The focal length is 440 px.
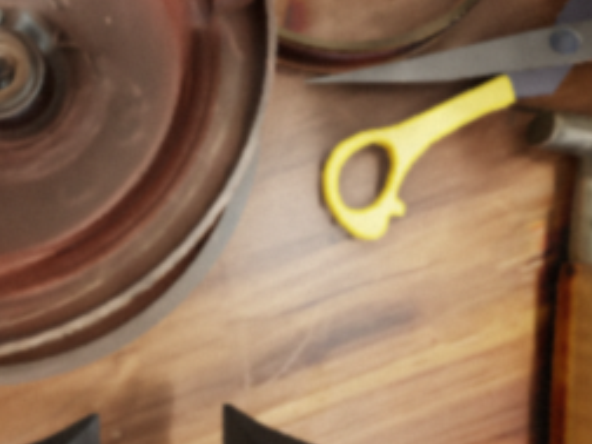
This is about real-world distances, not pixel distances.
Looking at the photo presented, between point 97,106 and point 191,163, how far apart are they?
0.181 feet

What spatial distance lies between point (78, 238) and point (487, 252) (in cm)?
20.3

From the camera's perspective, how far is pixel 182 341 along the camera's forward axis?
21.3 cm

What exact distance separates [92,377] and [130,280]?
0.086m

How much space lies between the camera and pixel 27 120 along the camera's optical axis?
170 millimetres

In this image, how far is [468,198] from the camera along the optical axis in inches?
10.33

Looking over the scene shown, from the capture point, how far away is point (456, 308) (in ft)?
0.831

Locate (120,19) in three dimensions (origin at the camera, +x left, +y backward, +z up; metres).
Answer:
(0.082, -0.179, 0.092)

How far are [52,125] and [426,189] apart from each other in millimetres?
192

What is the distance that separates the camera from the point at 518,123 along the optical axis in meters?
0.275

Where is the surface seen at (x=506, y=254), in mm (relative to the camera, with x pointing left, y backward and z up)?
(-95, -264, -15)

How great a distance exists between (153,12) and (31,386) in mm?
186

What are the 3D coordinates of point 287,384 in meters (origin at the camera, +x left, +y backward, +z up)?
(0.011, -0.225, -0.078)

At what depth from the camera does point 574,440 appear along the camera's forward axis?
23.7cm

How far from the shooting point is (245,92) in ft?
0.551

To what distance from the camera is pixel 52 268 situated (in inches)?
5.86

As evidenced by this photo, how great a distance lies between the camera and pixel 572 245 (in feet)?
0.847
